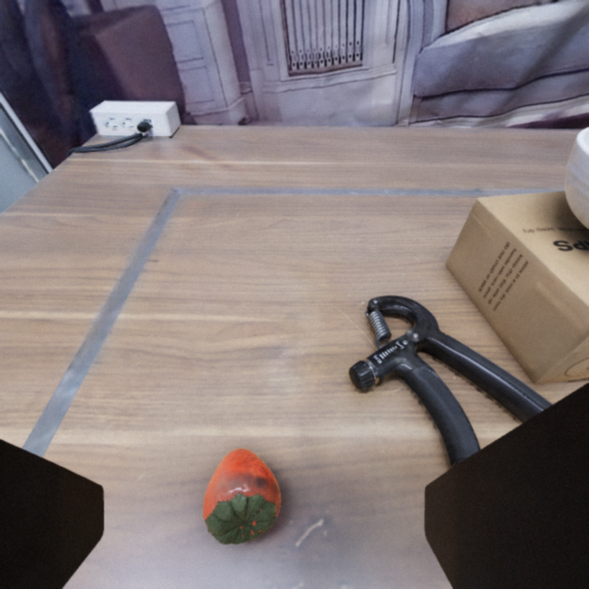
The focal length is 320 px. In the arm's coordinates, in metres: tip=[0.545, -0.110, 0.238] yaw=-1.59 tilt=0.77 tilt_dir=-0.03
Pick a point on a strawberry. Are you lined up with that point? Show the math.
Strawberry: at (239, 505)
Going straight down, the gripper lands at: (279, 562)
Error right in the picture ≈ -0.020 m
Error up in the picture ≈ 0.020 m
Picture right, in the arm's axes = (cos(yaw), sin(yaw)) = (cos(-1.59), sin(-1.59)) = (-0.019, -1.000)
Picture up, in the arm's axes = (-sin(yaw), cos(yaw)) = (1.000, -0.019)
Move = error right × picture right + error up × picture up = -0.020 × (-0.019, -1.000) + 0.020 × (1.000, -0.019) = (0.020, 0.020) m
Target = tip + move = (0.545, -0.110) + (0.020, 0.020) = (0.565, -0.090) m
Distance to move = √(0.020² + 0.020²) = 0.028 m
Lined up (within 0.02 m)? 0.028 ≥ 0.02, so no
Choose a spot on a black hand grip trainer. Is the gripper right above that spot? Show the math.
Black hand grip trainer: at (396, 354)
Going straight down, the gripper lands at: (279, 562)
Error right in the picture ≈ 0.089 m
Error up in the picture ≈ 0.127 m
Picture right, in the arm's axes = (cos(yaw), sin(yaw)) = (cos(-1.59), sin(-1.59)) = (-0.019, -1.000)
Picture up, in the arm's axes = (-sin(yaw), cos(yaw)) = (1.000, -0.019)
Move = error right × picture right + error up × picture up = 0.089 × (-0.019, -1.000) + 0.127 × (1.000, -0.019) = (0.125, -0.091) m
Target = tip + move = (0.545, -0.110) + (0.125, -0.091) = (0.670, -0.201) m
Distance to move = √(0.125² + (-0.091)²) = 0.155 m
Lined up (within 0.02 m)? 0.155 ≥ 0.02, so no
